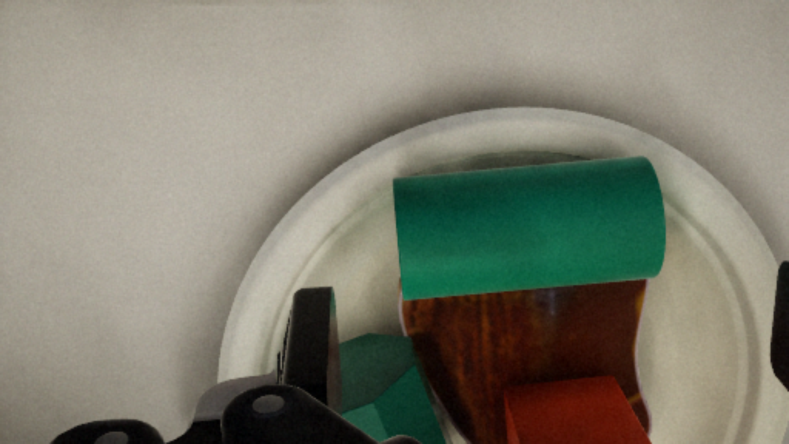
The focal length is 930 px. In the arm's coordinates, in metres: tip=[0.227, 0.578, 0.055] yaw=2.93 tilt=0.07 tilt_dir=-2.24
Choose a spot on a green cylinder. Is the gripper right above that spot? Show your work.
Green cylinder: pixel (464, 213)
Spot straight below the gripper: (509, 239)
Gap right in the picture ≈ -0.010 m
Gap up in the picture ≈ 0.006 m
Picture right, in the arm's axes = (cos(yaw), sin(yaw)) = (cos(2.93), sin(2.93)) = (-0.978, 0.210)
Picture up, in the arm's axes = (-sin(yaw), cos(yaw)) = (-0.210, -0.978)
Move = gap right × picture right + gap up × picture up = -0.010 × (-0.978, 0.210) + 0.006 × (-0.210, -0.978) = (0.009, -0.008) m
New position = tip + move = (0.227, 0.578) + (0.009, -0.008) = (0.236, 0.570) m
Length of the move = √(0.009² + (-0.008)²) = 0.012 m
Lined up (within 0.02 m)? 0.012 < 0.02, so yes
